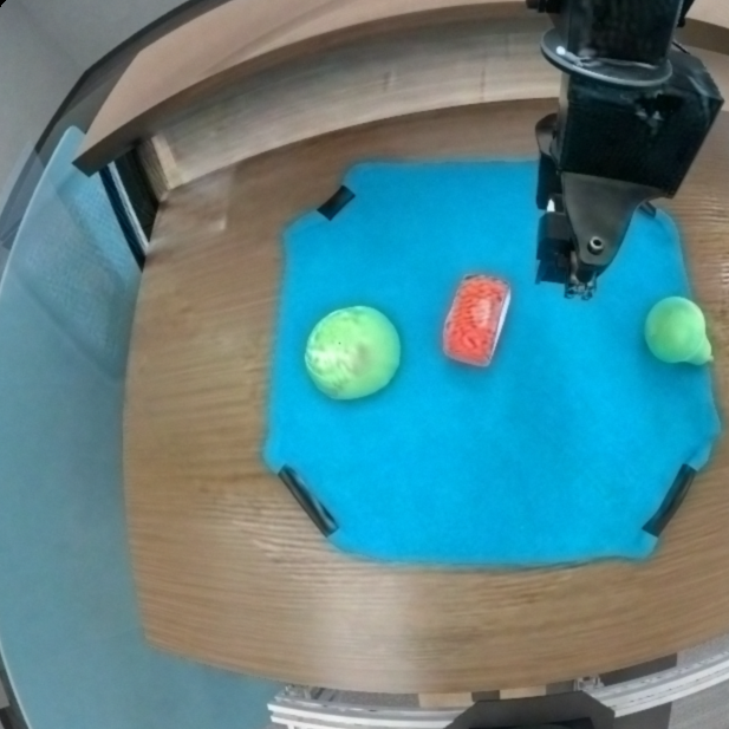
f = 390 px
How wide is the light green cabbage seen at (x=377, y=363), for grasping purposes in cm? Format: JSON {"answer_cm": 6.2}
